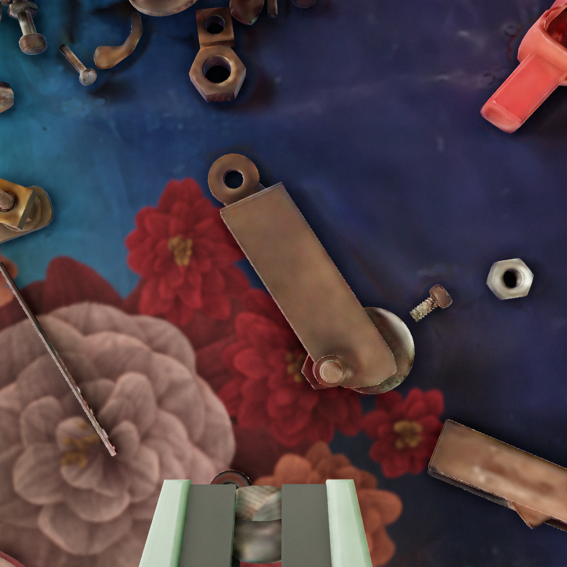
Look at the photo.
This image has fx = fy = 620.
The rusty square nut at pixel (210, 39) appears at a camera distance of 21.7 centimetres.
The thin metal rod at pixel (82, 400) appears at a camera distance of 20.7 centimetres.
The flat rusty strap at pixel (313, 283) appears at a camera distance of 20.1 centimetres.
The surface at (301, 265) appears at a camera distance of 20.3 centimetres.
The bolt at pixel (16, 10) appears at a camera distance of 21.2 centimetres.
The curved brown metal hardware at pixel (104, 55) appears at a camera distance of 21.9 centimetres.
